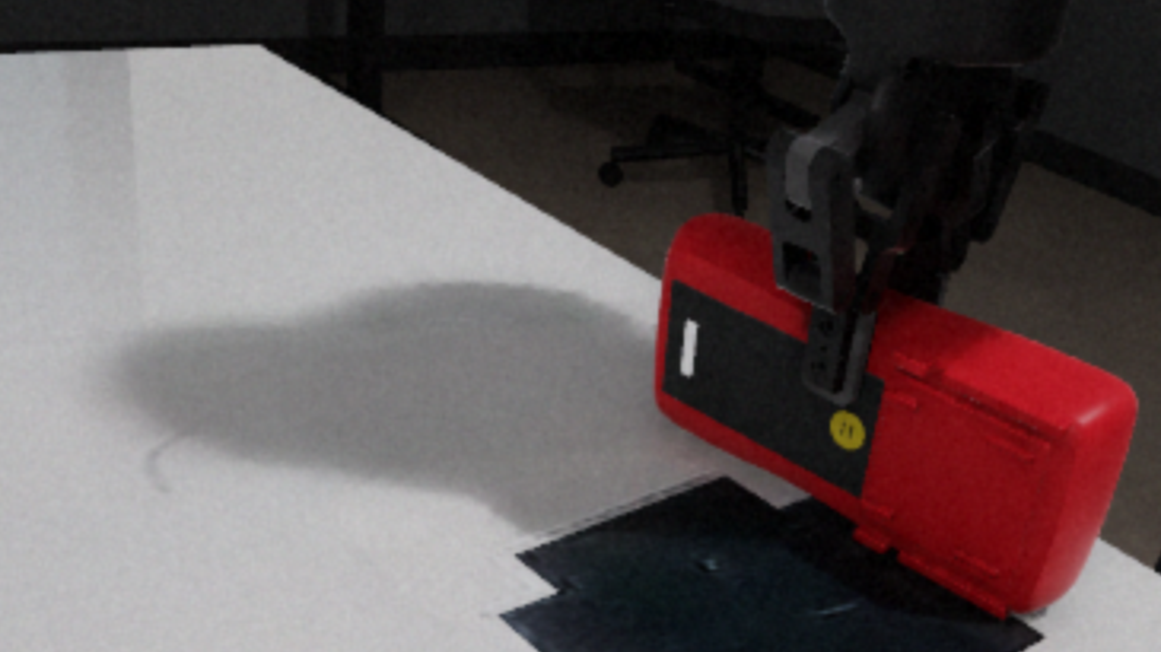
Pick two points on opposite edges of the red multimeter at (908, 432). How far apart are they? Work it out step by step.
Real size ≈ 18.5 cm
Opposite edges: (658, 326), (1103, 516)
Size in pixels = √((1103 - 658)² + (516 - 326)²) = 484 px
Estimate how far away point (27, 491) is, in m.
0.420
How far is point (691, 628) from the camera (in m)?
0.416
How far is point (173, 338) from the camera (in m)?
0.524
